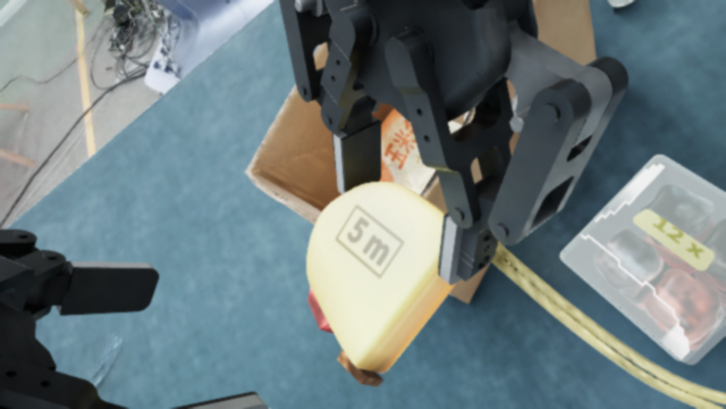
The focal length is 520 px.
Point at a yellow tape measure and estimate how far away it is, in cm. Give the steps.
Position in the image: (365, 282)
Edges: (326, 331), (425, 199)
Apparent span = sqrt((425 - 326)^2 + (331 - 199)^2) = 165 px
Physical span ≈ 7.4 cm
Depth = focal length * physical span / apparent span = 520 * 7.4 / 165 = 23.3 cm
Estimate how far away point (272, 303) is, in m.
0.513
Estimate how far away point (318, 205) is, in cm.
43.0
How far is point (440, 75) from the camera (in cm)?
15.6
